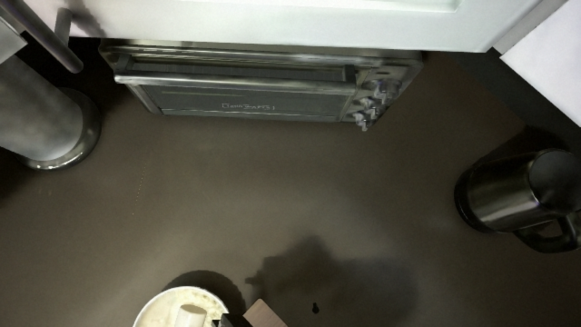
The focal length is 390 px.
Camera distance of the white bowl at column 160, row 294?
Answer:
Roughly 631 mm from the viewpoint.
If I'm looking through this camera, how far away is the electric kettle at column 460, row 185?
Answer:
I'd estimate 753 mm.
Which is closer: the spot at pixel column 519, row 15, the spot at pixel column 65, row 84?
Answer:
The spot at pixel column 519, row 15.
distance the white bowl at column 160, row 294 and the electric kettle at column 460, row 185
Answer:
Best guess: 582 mm.
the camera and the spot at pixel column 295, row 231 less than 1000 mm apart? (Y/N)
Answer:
Y
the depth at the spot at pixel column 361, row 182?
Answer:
768 mm.
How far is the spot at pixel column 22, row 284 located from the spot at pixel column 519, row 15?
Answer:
roughly 825 mm
